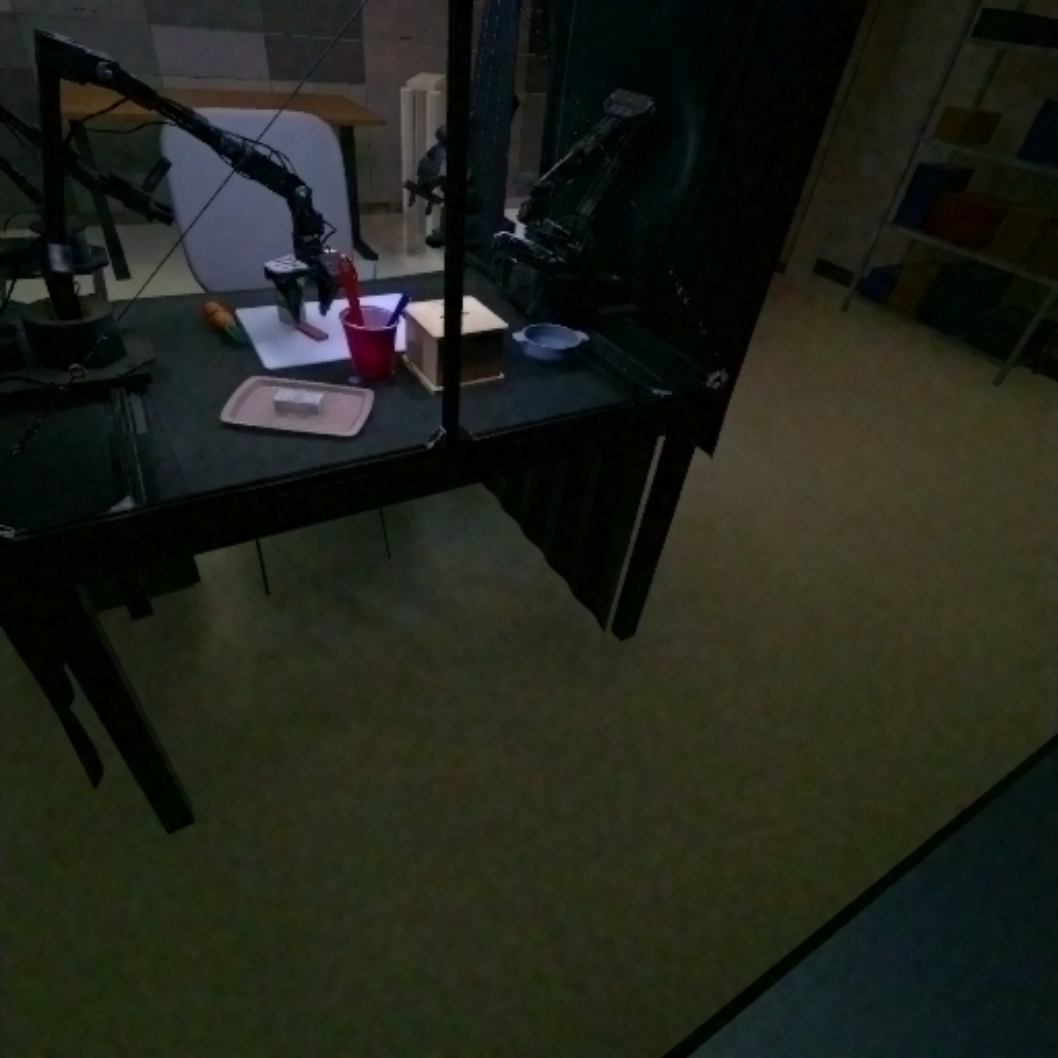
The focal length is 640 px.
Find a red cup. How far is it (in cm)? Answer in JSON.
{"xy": [368, 354], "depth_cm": 111.0}
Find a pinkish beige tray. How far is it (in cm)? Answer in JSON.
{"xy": [348, 399], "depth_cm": 109.9}
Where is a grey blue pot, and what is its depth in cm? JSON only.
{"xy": [550, 337], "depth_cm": 133.3}
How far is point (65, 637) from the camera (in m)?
0.872
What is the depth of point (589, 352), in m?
1.343
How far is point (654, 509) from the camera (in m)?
1.463
